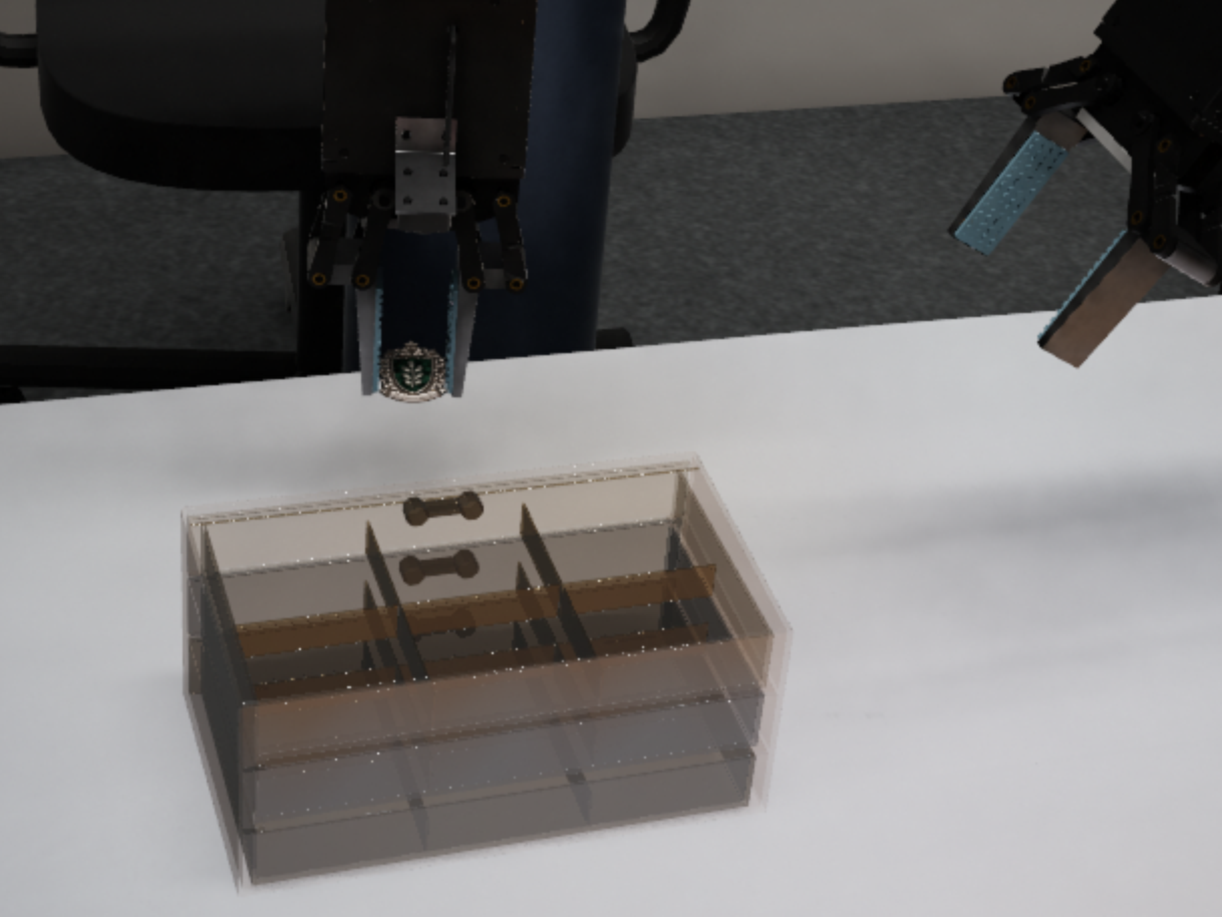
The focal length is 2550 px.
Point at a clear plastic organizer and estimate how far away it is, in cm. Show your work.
Pixel: (326, 743)
Opposite edges: (186, 705), (782, 611)
Apparent size = sqrt((782 - 186)**2 + (705 - 611)**2) = 603 px
True size ~ 25.5 cm
Depth = focal length * true size / apparent size = 2550 * 25.5 / 603 = 107.8 cm
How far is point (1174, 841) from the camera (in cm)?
112.8
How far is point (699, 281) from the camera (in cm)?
275.8
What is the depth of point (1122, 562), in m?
1.307
